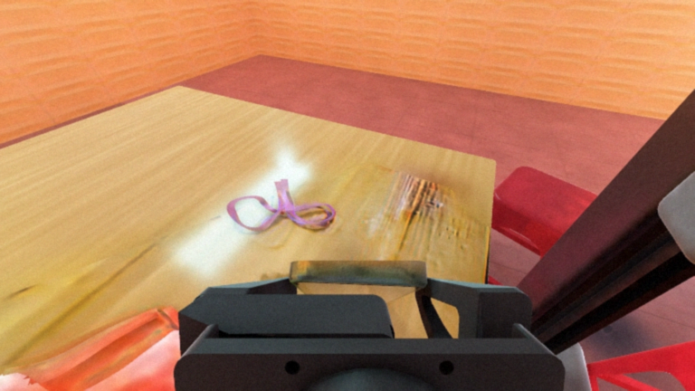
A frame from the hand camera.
<question>How much distance separates the camera from the purple ribbon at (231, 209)? Give it in inches. Answer in a sentence.</question>
<answer>I'd say 14.8 inches.</answer>
<question>Tell me the up/down offset of the purple ribbon relative to the end effector's line of sight in the wrist image. Give it in inches. Answer in a sentence.</question>
<answer>Jog 0.5 inches up.</answer>
<question>Right or left: which way to slide the gripper toward the purple ribbon? Answer in a sentence.</question>
<answer>I'd say left.</answer>
